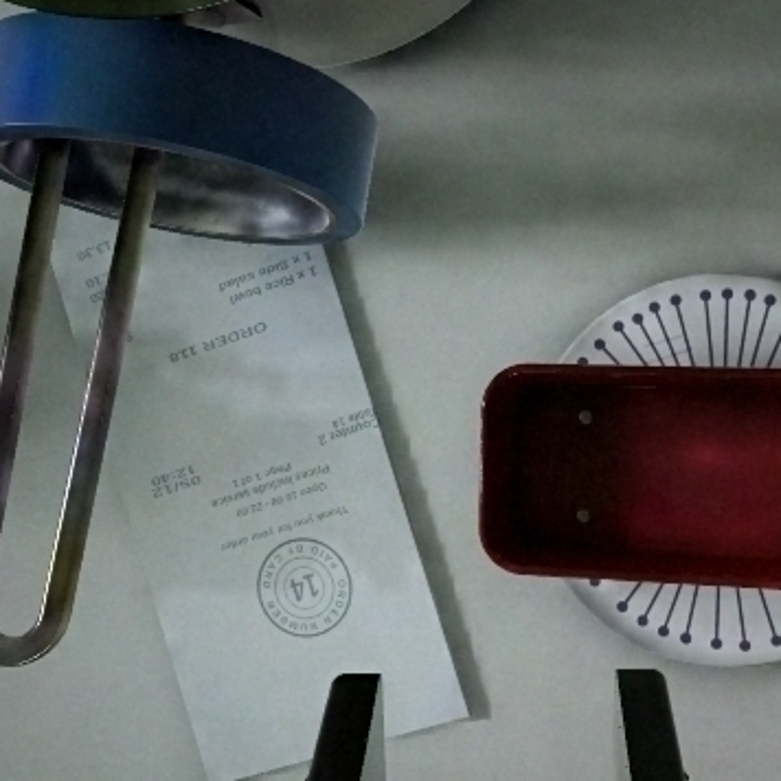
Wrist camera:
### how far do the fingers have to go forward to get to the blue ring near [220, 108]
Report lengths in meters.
0.115 meters

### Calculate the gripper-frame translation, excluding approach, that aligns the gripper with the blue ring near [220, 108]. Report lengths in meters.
left 0.059 meters; up 0.070 meters

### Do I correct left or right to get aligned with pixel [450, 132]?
left

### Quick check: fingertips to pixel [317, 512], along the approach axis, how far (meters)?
0.179 meters

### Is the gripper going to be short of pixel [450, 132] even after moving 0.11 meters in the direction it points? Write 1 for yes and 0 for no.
1

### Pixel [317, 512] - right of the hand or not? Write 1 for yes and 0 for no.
0

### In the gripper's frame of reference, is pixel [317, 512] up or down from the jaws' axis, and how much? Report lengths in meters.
down 0.050 meters

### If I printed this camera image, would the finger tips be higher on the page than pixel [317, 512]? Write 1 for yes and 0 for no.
0

